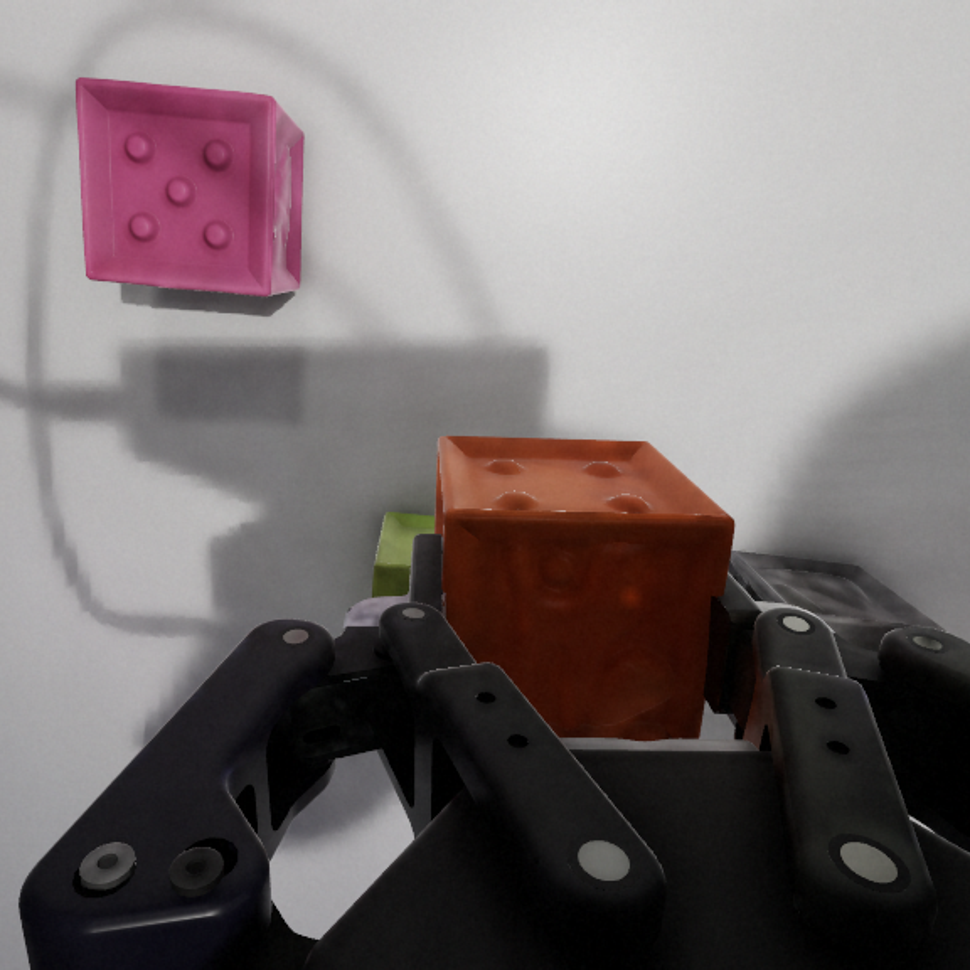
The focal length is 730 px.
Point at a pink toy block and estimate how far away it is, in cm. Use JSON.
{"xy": [194, 192], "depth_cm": 21.0}
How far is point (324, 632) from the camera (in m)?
0.118
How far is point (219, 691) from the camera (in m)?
0.102
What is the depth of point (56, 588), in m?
0.304
